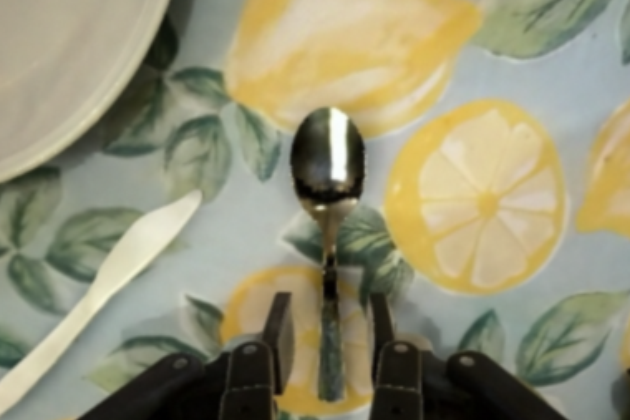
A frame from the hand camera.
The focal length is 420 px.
Shift the hand to face the steel teaspoon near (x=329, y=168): how much over and up or down?
Answer: 1 mm left, 57 mm up
Using the camera on my hand, how far up or down is the thin white utensil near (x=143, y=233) from where I point?
Answer: 30 mm up
What advance is still needed to bring the fingertips level with the steel teaspoon?
Answer: 12 mm
can u tell if the thin white utensil is left or right of gripper
Answer: left
